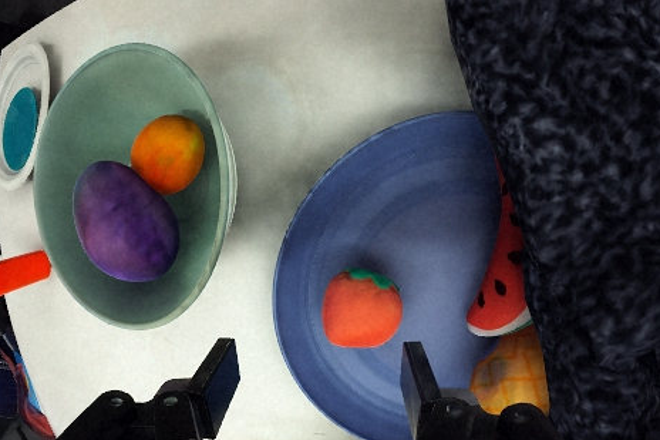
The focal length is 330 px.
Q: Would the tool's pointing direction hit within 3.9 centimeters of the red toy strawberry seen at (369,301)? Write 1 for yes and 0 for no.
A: 1
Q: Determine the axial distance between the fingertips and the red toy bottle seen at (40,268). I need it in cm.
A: roughly 12.2 centimeters
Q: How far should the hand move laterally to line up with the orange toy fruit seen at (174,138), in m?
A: left 0.091 meters
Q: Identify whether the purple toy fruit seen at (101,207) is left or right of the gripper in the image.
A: left
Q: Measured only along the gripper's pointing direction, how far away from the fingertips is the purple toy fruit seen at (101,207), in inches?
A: roughly 1.3 inches
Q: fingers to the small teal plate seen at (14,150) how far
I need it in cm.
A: roughly 43.5 centimeters
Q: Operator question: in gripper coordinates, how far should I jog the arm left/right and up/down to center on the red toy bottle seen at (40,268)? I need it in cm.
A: left 33.0 centimeters, then down 1.9 centimeters
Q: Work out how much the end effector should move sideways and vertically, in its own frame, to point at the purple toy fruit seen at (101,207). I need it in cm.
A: left 12.7 centimeters, then up 5.7 centimeters
